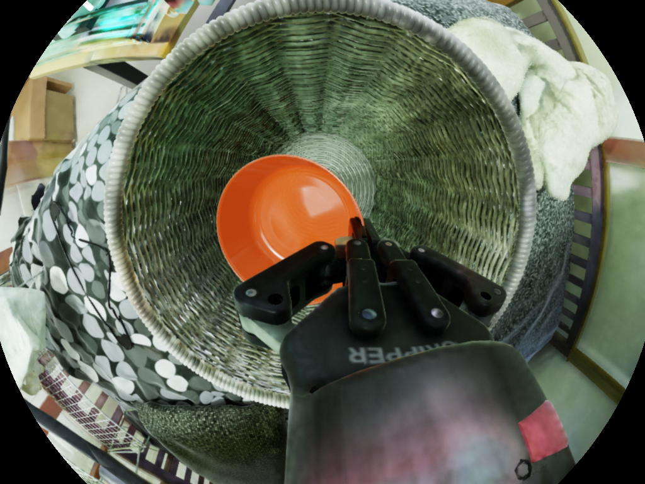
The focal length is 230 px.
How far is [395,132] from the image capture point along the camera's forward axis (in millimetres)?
205

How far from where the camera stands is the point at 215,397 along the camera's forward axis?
0.46m

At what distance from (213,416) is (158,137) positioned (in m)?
0.59

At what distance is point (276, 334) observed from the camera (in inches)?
3.03

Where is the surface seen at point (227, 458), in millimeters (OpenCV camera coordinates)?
(-245, 560, 379)

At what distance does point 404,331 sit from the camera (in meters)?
0.07

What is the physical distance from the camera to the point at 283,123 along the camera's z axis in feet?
0.80

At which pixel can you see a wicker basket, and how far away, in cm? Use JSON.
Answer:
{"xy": [290, 106], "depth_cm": 19.9}

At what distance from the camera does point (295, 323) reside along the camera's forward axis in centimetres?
23.4

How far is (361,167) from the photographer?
13.41 inches

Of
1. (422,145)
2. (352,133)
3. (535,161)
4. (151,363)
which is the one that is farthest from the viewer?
(151,363)

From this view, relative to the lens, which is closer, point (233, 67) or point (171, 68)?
point (171, 68)

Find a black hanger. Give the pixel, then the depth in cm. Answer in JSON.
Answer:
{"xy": [125, 341], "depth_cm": 37.8}

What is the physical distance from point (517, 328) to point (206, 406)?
98.5 centimetres

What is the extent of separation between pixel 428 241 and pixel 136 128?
0.26m

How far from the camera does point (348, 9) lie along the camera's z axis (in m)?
0.07

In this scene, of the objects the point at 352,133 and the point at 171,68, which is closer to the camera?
the point at 171,68

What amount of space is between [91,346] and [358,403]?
760 mm

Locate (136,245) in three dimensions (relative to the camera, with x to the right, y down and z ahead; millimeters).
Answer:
(-122, 2, 119)
